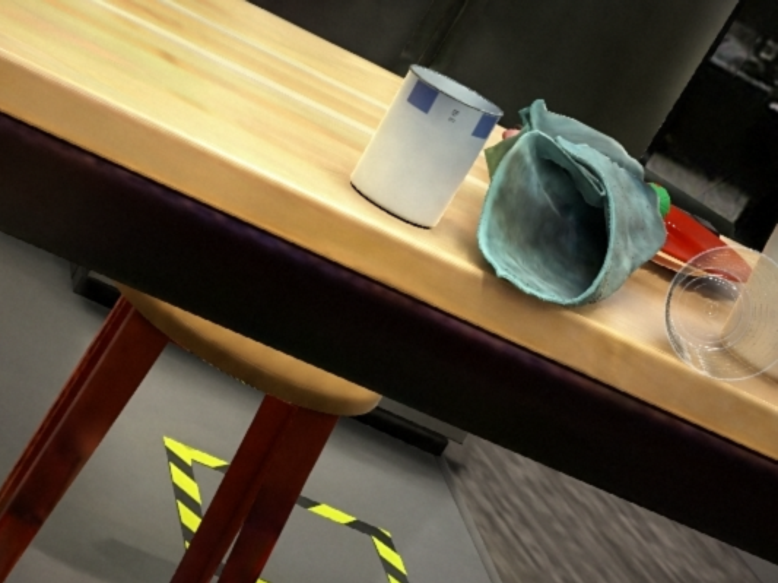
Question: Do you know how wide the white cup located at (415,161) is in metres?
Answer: 0.07

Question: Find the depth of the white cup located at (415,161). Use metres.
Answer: 1.29

